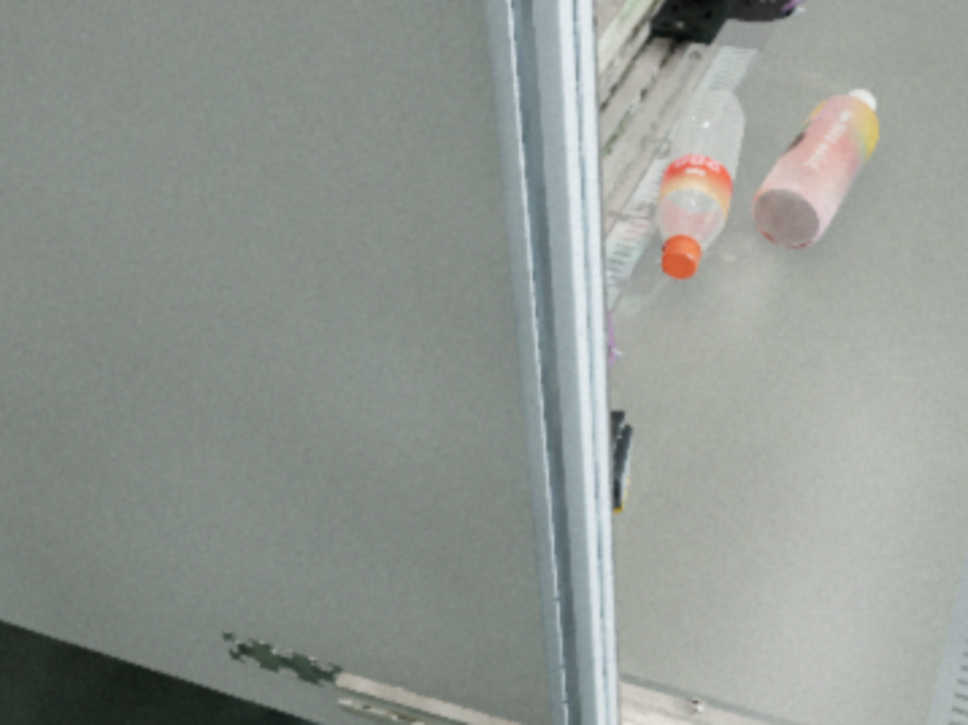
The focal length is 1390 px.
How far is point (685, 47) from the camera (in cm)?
146.7
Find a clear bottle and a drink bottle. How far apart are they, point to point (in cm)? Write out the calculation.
Clear bottle: at (701, 206), depth ≈ 116.0 cm
Drink bottle: at (796, 190), depth ≈ 115.8 cm
Offset across the image ≈ 8.0 cm
Depth offset = 116.0 − 115.8 = 0.2 cm
Straight-line distance = √(offset across the image² + depth offset²) = √(8.0² + 0.2²) = 8.0 cm
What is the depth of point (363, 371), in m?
0.69
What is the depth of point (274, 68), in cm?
57.9
